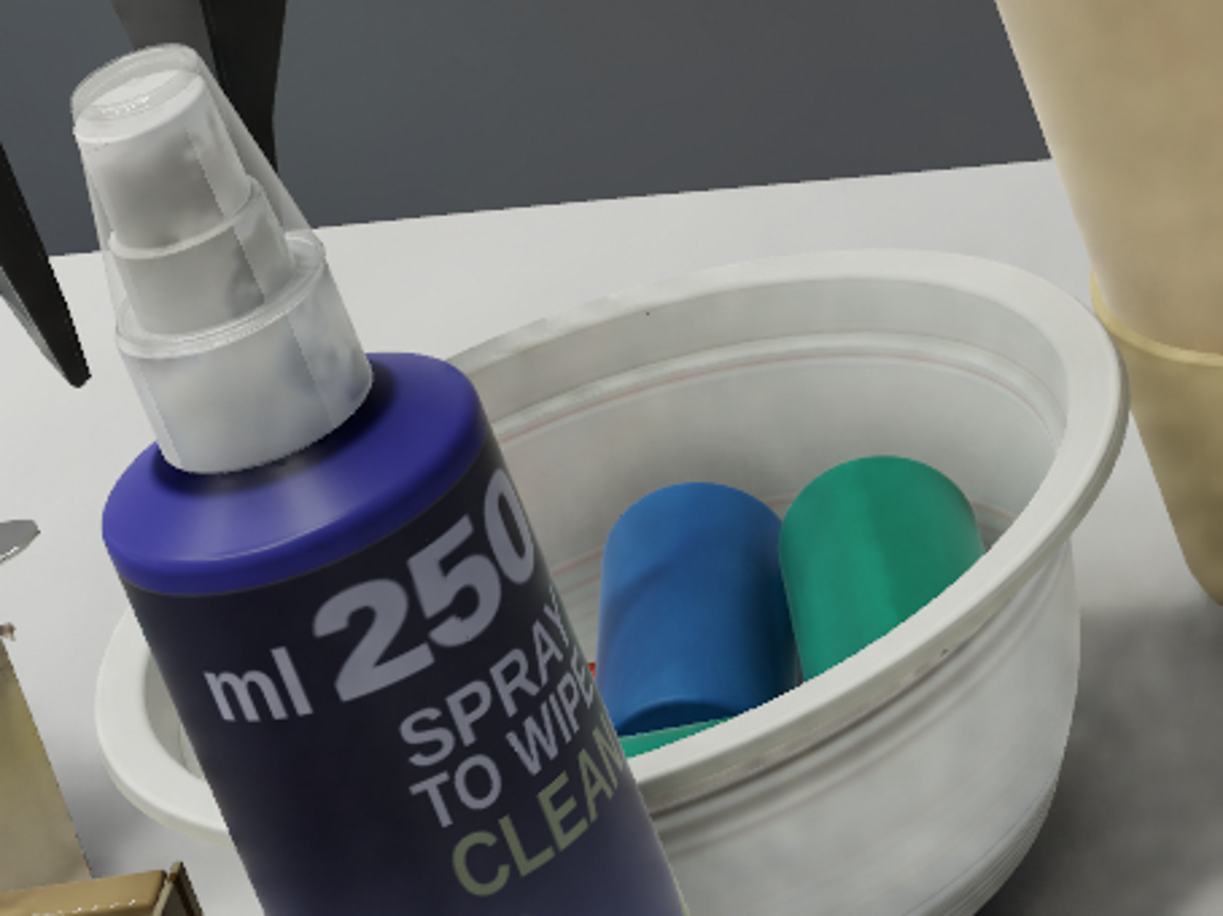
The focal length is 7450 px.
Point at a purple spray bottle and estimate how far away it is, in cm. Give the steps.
Pixel: (367, 534)
Endpoints: (178, 714), (546, 564)
Span in the image = sqrt((546 - 178)^2 + (714 - 564)^2) = 397 px
True span: about 5.0 cm
Depth = focal length * true span / span in the image = 7450 * 5.0 / 397 = 93.8 cm
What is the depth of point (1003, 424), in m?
1.08
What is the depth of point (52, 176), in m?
2.85
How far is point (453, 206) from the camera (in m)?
2.77
